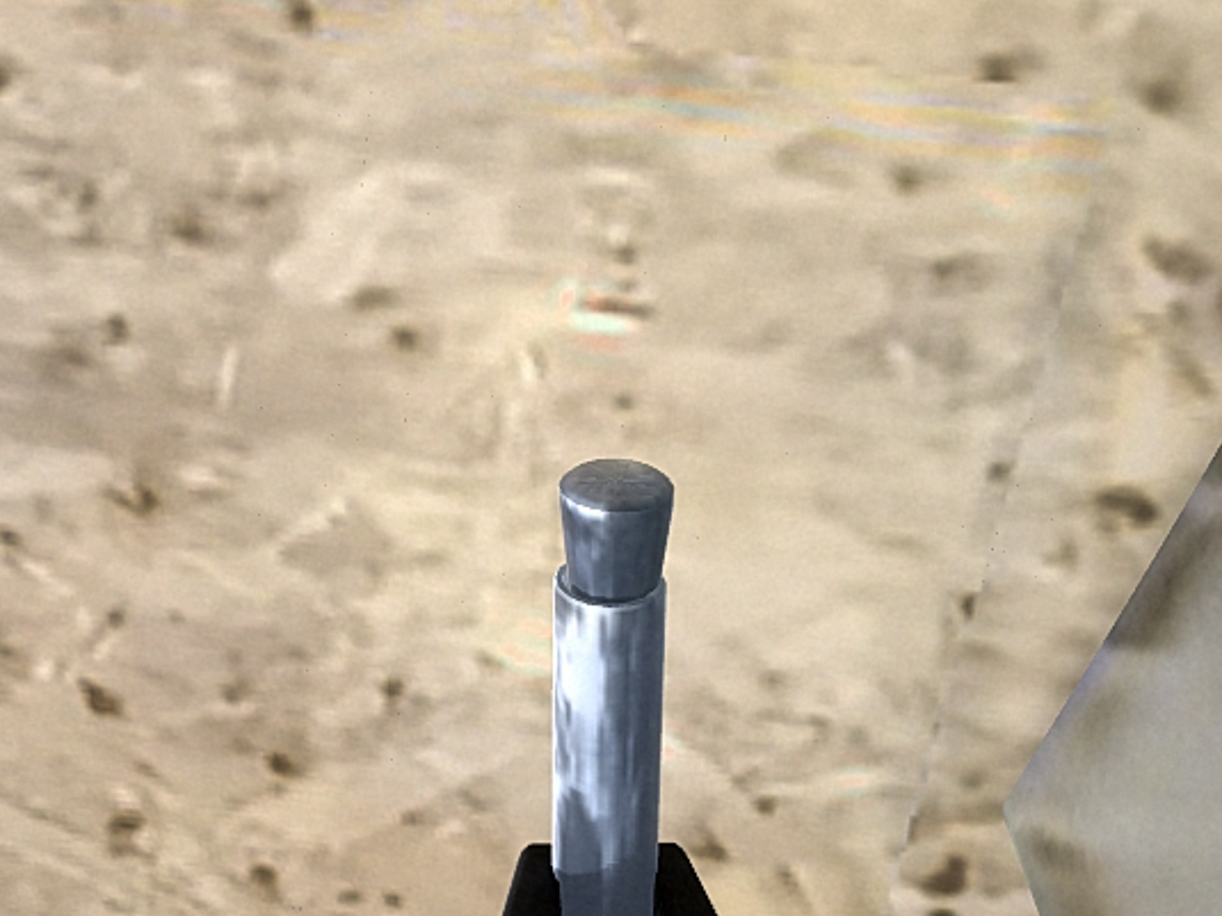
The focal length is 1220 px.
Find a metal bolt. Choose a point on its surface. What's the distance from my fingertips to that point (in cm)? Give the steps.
Where the fingertips would meet: at (599, 883), depth: about 12.0 cm
Metal bolt: at (604, 540), depth: about 9.8 cm
Ahead = object depth - fingertip depth = 9.8 - 12.0 = -2.2 cm
Right of the fingertips: about -0.1 cm
Down from the fingertips: about -3.8 cm
Distance = sqrt(ahead^2 + right^2 + down^2) = sqrt((-2.2)^2 + (-0.1)^2 + (-3.8)^2) = 4.4 cm
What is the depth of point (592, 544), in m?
0.098
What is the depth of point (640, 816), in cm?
10.6
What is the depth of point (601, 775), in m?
0.103
